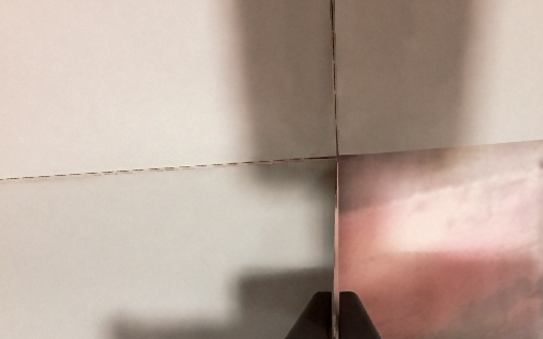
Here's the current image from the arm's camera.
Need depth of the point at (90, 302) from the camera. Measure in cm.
12.9 centimeters
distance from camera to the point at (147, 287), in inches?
5.0 inches
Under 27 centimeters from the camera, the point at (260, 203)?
yes
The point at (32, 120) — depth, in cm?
11.0 centimeters
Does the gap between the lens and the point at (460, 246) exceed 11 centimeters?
yes
